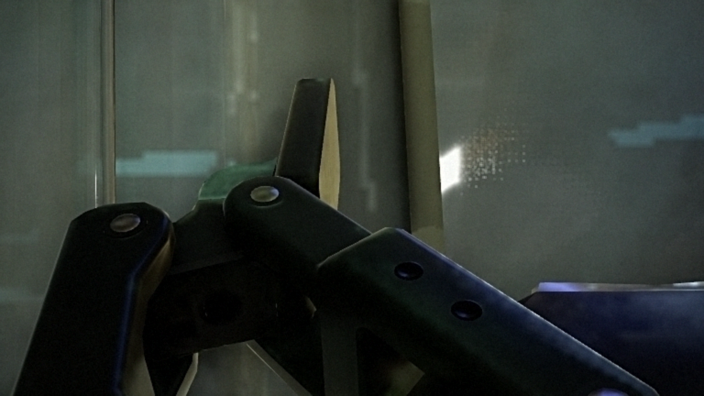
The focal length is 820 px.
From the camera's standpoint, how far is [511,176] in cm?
16.4

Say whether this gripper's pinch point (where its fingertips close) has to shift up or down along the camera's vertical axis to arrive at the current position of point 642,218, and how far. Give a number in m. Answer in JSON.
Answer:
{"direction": "down", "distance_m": 0.027}

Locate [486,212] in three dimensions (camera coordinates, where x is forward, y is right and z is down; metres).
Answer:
(0.162, 0.027, 0.003)

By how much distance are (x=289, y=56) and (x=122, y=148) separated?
0.128 ft

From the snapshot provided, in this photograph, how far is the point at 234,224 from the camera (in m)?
0.110

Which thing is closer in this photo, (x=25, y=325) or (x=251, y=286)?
(x=251, y=286)

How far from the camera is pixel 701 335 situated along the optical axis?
91 millimetres

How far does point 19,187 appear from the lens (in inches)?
5.86

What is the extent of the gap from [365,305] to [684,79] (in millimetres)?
113

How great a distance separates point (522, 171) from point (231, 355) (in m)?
0.068

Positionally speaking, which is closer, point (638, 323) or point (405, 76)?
point (638, 323)

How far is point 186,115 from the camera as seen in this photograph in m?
0.155

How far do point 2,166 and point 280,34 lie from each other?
0.195 ft

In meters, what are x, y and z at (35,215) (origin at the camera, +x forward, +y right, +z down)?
(0.148, -0.058, 0.003)

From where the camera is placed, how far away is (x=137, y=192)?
0.152 meters

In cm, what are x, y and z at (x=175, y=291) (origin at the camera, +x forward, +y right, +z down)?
(11.1, -2.4, 1.3)

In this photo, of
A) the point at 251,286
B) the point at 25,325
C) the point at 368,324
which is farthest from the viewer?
the point at 25,325

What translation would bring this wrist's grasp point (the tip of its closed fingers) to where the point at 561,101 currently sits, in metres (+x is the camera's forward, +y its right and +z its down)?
(0.001, 0.003, 0.003)

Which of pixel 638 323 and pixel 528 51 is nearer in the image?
pixel 638 323

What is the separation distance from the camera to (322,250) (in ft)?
0.332

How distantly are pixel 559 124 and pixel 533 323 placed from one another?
0.299 ft

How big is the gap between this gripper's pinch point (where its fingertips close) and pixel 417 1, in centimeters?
3.3

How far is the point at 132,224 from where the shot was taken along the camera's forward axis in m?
0.108

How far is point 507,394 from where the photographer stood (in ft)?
0.249

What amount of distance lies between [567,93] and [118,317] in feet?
0.356

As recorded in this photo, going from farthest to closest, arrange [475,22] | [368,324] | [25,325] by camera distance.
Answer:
[475,22] → [25,325] → [368,324]

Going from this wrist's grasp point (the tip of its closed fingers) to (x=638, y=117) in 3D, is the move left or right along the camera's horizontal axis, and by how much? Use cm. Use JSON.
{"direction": "right", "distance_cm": 1.9}
